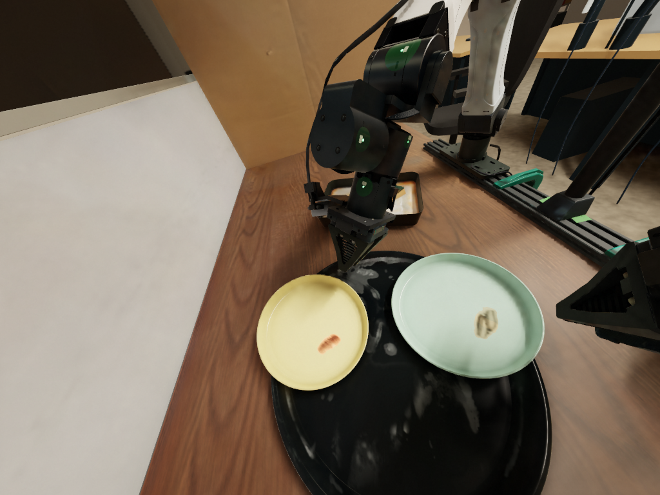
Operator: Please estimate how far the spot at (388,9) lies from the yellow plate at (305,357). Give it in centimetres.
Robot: 112.6 cm.
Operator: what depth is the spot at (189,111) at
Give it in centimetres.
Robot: 63.4 cm.
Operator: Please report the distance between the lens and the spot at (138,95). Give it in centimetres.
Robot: 44.7 cm.
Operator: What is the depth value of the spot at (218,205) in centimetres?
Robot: 64.3 cm.
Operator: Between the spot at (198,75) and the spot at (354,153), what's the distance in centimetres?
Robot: 95.1 cm.
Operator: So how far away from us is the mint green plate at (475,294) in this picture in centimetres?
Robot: 30.1 cm.
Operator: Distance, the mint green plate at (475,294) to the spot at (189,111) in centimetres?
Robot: 92.7 cm.
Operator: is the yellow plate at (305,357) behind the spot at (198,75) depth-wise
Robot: No.
